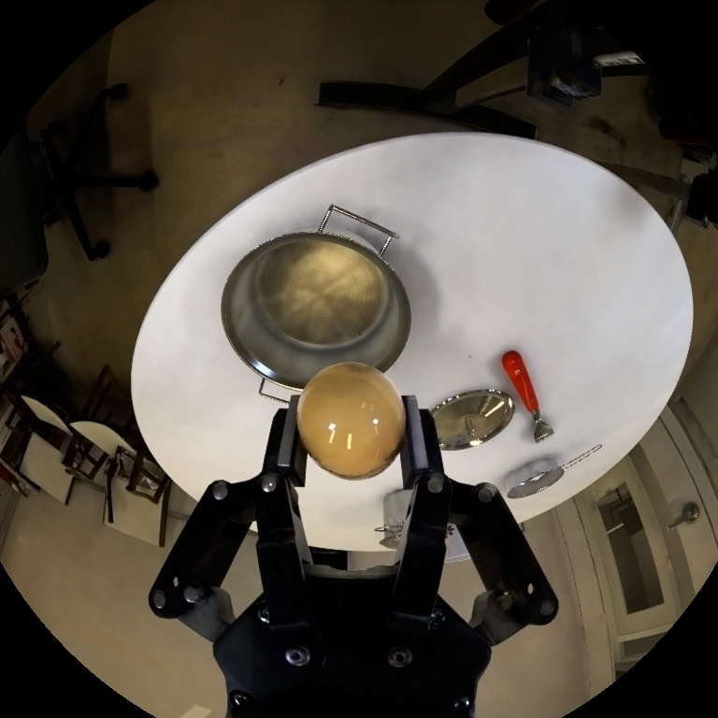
1. Estimate, in the real 3D scene, the distance from the steel lid near 490,409 to the steel pot near 270,294. Use inches.
About 8.6 inches apart.
2. depth from camera for the steel lid near 490,409
Use inches.
Around 9.9 inches.
3. What's the depth to the office chair near 150,177, in inches?
About 23.8 inches.
4. How far into the scene is the steel pot near 270,294, counting from the camera, in inches?
Its depth is about 6.7 inches.
5. How far into the scene is the surface at 154,391, counting from the camera, in inches?
Roughly 9.1 inches from the viewpoint.
6. What's farther from the viewpoint: the surface at 200,107 or the surface at 348,580?
The surface at 200,107 is further away.
7. Which would the camera see as farther away: the surface at 562,440 or the surface at 527,619?
Probably the surface at 562,440.
